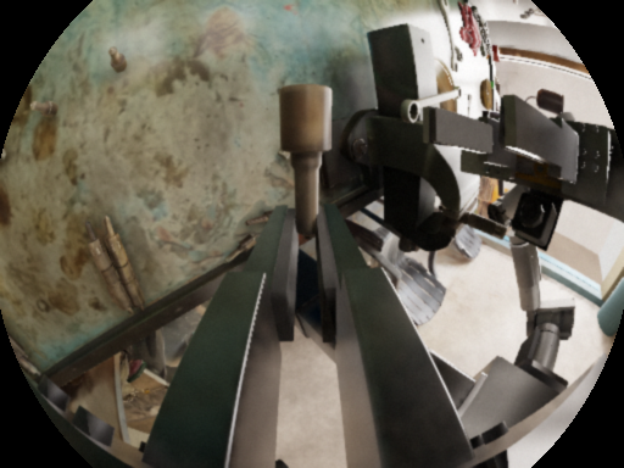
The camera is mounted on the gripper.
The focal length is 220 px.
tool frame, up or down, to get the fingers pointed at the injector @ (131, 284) down
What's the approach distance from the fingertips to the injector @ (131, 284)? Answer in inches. 2.5 inches
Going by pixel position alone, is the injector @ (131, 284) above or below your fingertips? below
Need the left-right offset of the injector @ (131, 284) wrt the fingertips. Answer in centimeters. left 18.6 centimeters
